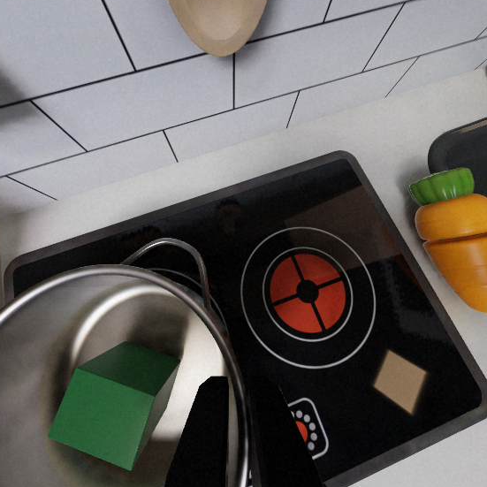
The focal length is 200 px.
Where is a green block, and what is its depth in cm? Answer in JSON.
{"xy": [133, 386], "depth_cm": 8.4}
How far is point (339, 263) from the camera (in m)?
0.138
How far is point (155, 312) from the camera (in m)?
0.128
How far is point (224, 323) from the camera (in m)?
0.129
